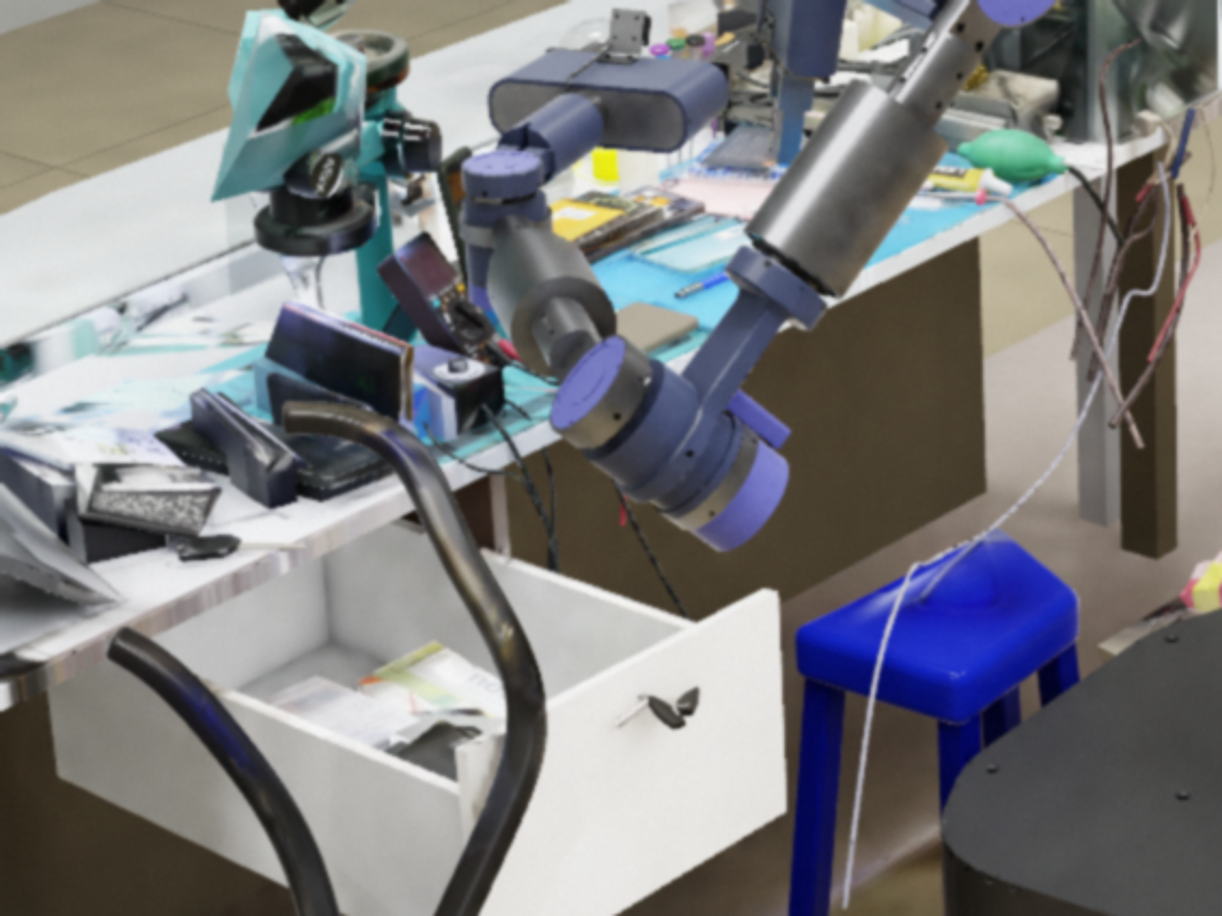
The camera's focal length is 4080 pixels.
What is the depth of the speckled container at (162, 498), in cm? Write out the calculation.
Real span: about 10.7 cm
Edge pixels: (75, 486), (215, 506)
Apparent span = sqrt((215 - 75)^2 + (506 - 486)^2) = 141 px
Distance from the camera = focal length * real span / apparent span = 4080 * 10.7 / 141 = 309.6 cm
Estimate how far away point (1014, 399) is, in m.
5.069
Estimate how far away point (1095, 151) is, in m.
3.737
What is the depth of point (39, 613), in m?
2.921
